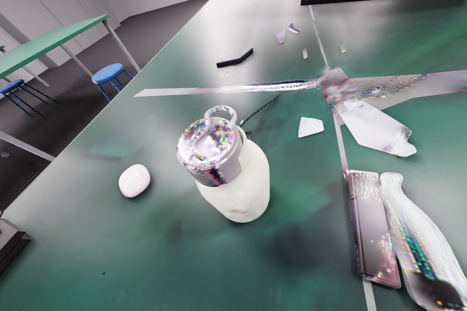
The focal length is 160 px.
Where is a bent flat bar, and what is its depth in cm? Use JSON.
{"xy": [236, 57], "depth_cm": 43.2}
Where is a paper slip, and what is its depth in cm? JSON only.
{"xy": [318, 126], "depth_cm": 25.4}
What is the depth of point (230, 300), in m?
0.158
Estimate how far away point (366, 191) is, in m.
0.177
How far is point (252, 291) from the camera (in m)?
0.159
